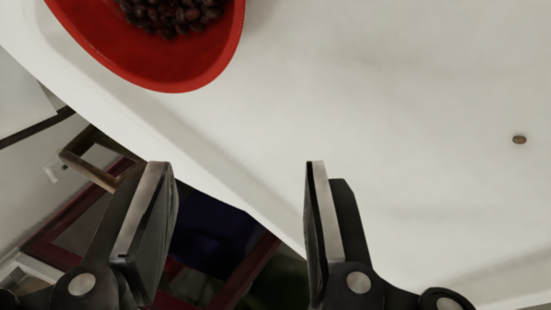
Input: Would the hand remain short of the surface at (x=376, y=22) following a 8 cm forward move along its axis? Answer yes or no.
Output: yes
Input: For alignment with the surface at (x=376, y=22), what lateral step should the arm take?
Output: right by 7.1 cm
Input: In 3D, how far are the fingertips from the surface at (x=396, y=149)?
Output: 17.6 cm
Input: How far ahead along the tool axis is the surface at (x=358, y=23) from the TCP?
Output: 13.3 cm
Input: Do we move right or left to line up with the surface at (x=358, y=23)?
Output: right
